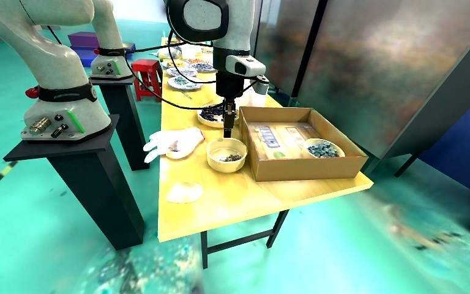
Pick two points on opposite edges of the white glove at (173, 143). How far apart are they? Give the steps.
Real span ≈ 18.5 cm
Edge pixels: (143, 148), (202, 140)
Span in pixels = √((202 - 143)² + (148 - 140)²) = 60 px
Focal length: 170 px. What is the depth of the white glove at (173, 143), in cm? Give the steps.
Depth = focal length · real span / span in pixels = 170 · 18.5 / 60 = 52.4 cm
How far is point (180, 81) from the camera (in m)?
1.066
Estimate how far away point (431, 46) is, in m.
0.934
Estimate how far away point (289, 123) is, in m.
0.745
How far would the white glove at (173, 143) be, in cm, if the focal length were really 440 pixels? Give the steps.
Depth = focal length · real span / span in pixels = 440 · 18.5 / 60 = 135.7 cm
